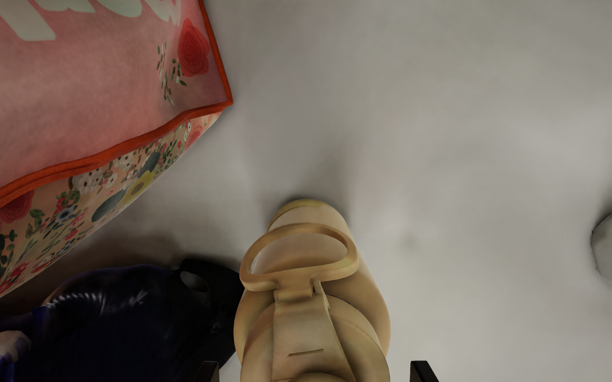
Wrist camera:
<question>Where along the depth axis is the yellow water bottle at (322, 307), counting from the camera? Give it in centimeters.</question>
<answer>14.9 cm</answer>
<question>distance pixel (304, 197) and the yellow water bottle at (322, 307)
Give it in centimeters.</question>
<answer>23.9 cm</answer>
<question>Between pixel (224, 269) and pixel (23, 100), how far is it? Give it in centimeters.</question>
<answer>27.5 cm</answer>
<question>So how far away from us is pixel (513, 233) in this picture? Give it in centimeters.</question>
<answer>39.1 cm</answer>
